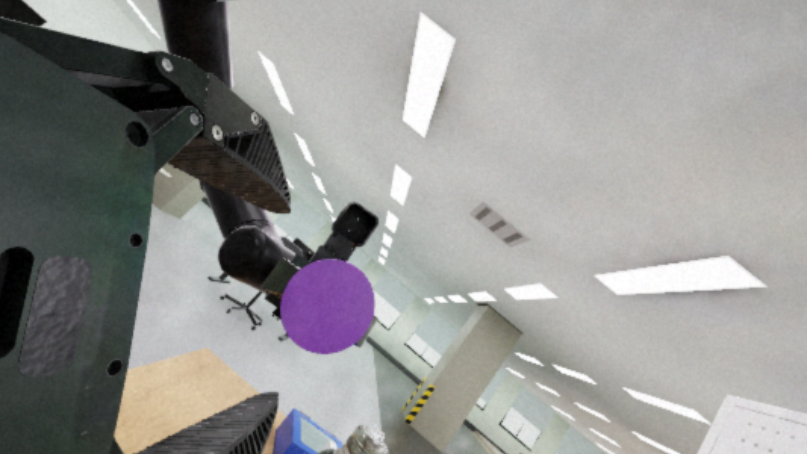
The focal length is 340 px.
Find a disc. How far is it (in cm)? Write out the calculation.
Pixel: (339, 298)
Endpoints: (292, 341), (361, 272)
Size in pixels = sqrt((361 - 292)^2 + (341 - 272)^2) = 98 px
Real size: about 6.2 cm
Depth = focal length * real size / size in pixels = 340 * 6.2 / 98 = 21.5 cm
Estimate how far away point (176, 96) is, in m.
0.105
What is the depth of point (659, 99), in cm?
151.4
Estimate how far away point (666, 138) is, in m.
1.633
